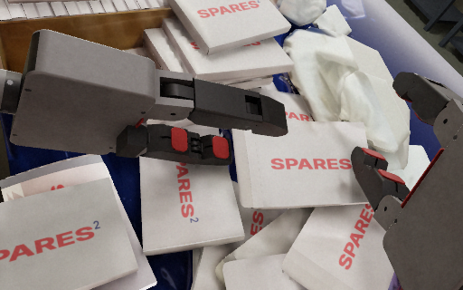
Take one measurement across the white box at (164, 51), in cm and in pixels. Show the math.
Actual span: about 3.4 cm
Edge pixels: (155, 57), (172, 46)
Apparent span = sqrt((172 - 155)^2 + (57 - 46)^2) = 20 px
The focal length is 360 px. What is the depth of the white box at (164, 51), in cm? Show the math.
Distance from the camera = focal length * actual span / apparent span = 360 * 3.4 / 20 = 61.2 cm
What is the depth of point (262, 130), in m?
0.452
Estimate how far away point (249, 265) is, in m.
0.478
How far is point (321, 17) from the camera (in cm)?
103.2
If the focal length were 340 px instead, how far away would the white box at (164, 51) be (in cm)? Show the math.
Distance from the camera = focal length * actual span / apparent span = 340 * 3.4 / 20 = 57.8 cm
